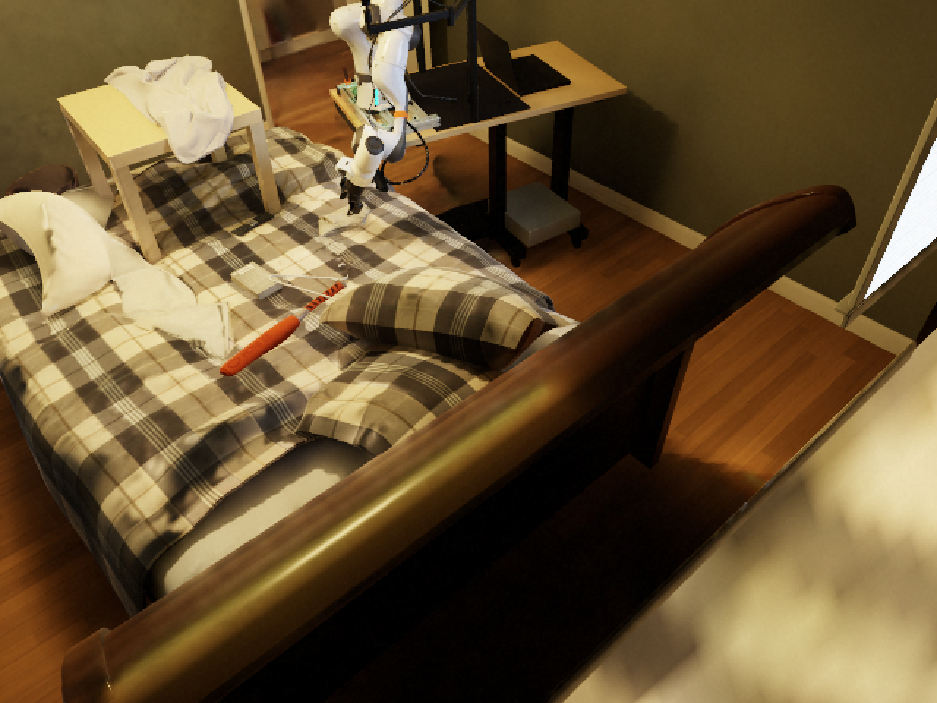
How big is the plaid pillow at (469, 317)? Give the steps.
True span ~ 59.6 cm
Edges: (348, 292), (544, 333)
Span in the image = sqrt((544 - 348)**2 + (333 - 292)**2) = 200 px
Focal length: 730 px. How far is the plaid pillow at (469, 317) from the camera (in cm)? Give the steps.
Depth = focal length * true span / span in the image = 730 * 59.6 / 200 = 217.5 cm
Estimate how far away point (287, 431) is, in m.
2.041
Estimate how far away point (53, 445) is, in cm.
206.1
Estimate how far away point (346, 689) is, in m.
2.151
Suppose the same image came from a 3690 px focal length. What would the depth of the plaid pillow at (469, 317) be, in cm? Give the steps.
Depth = focal length * true span / span in the image = 3690 * 59.6 / 200 = 1099.6 cm
